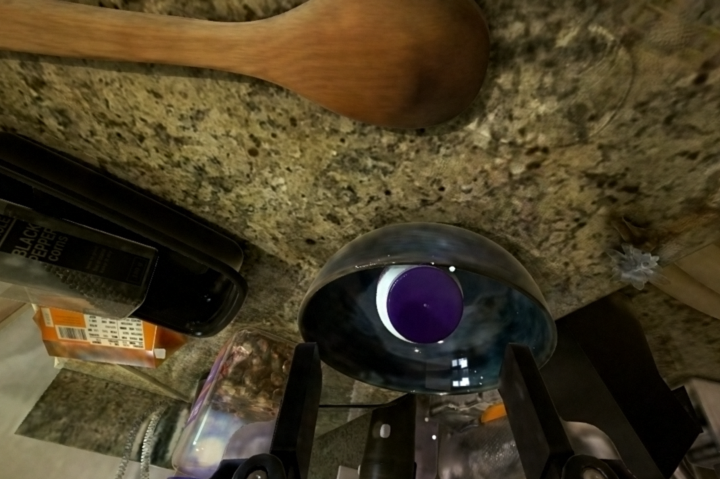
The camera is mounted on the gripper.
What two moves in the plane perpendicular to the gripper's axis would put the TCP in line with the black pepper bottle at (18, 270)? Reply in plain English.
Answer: The sideways and vertical offset from the gripper's axis to the black pepper bottle at (18, 270) is 26.4 cm left and 4.9 cm down.
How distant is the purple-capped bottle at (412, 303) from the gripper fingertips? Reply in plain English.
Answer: It's 5.5 cm.
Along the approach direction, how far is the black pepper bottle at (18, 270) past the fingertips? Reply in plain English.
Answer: I'd say 11.4 cm.
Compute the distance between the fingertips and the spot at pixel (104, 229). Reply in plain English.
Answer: Distance is 31.9 cm.
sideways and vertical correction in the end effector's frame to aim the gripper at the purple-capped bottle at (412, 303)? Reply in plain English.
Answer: To center the purple-capped bottle at (412, 303) on the tool axis, the gripper moves 0.5 cm right and 2.2 cm down.
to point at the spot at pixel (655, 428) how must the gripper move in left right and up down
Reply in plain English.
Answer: The offset is 25.1 cm right and 23.5 cm down.
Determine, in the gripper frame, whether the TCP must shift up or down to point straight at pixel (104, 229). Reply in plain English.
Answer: In the gripper frame, pointing straight at pixel (104, 229) requires the gripper to move down.
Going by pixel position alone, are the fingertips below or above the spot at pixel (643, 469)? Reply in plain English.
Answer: In the picture, the fingertips are above the spot at pixel (643, 469).
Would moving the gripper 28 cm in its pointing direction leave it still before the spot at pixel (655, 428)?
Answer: no
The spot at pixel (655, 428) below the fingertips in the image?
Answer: Yes.
